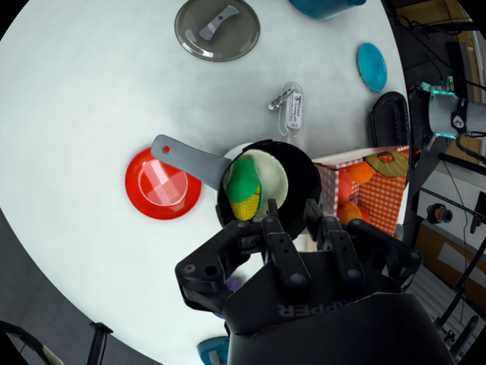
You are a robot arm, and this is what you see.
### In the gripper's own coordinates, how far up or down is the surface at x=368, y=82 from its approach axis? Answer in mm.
166 mm up

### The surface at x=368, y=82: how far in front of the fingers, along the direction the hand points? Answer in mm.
183 mm

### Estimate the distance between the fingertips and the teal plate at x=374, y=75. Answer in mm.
336 mm

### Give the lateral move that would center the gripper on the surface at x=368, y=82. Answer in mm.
181 mm to the right

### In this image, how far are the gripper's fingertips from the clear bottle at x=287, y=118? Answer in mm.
129 mm

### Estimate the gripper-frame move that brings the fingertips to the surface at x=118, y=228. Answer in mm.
225 mm to the left / 63 mm down / 35 mm forward

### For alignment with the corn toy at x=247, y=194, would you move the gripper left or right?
Left

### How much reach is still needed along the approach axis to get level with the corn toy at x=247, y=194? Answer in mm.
40 mm

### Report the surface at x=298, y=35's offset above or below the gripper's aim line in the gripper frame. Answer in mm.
212 mm up

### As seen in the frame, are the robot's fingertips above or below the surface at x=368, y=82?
Below

